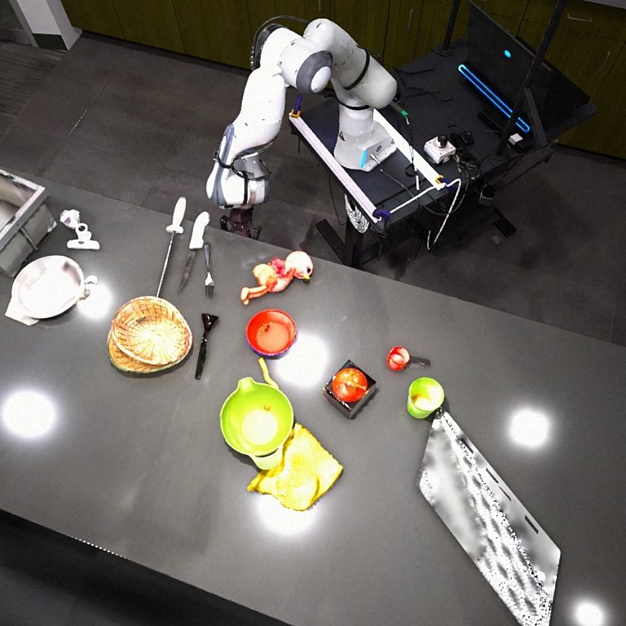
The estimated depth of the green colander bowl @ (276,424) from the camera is 1.52 metres.
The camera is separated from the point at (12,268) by 1.72 metres.
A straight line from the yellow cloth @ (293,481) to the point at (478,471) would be 0.47 metres long.
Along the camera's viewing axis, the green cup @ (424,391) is 1.53 metres out.
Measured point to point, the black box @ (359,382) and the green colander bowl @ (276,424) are 0.26 metres apart.
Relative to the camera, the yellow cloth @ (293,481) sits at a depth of 1.44 metres.
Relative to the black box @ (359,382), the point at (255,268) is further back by 0.23 metres.
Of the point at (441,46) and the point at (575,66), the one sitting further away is the point at (575,66).
